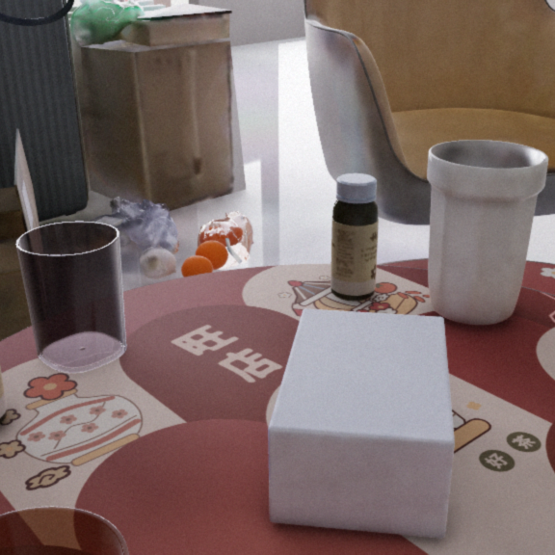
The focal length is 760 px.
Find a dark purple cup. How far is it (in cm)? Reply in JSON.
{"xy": [55, 269], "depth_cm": 50.0}
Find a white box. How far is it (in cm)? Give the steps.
Location: (361, 464)
Endpoints: (272, 412), (453, 428)
Size in the image = sqrt((453 - 272)^2 + (428 - 412)^2) = 182 px
Real size: about 9.1 cm
Depth = focal length * real size / size in the image = 760 * 9.1 / 182 = 38.0 cm
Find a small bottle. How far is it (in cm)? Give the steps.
Location: (357, 251)
Endpoints: (353, 301), (356, 173)
Size in the image = sqrt((356 - 353)^2 + (301 - 173)^2) = 128 px
Real size: about 10.8 cm
Depth = focal length * real size / size in the image = 760 * 10.8 / 128 = 64.1 cm
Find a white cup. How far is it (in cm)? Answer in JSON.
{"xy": [488, 223], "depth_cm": 56.6}
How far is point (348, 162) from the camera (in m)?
1.093
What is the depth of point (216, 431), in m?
0.475
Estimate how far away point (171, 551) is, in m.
0.380
